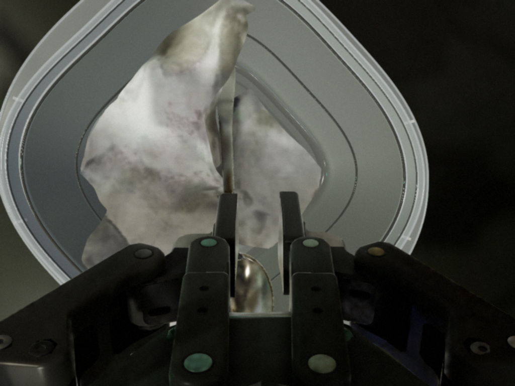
Do I correct left or right to get aligned with the point at (x=96, y=155)? Format: JSON Answer: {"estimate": "left"}
What lateral and vertical jog brings the TCP onto the line toward the point at (x=4, y=237)? [millimetres] Format: JSON Count right and up as positive. Answer: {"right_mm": -138, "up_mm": -57}
Lateral shift needed to align the end effector with the point at (x=459, y=82)? [millimetres] Format: JSON Count right as positive. Answer: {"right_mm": 113}
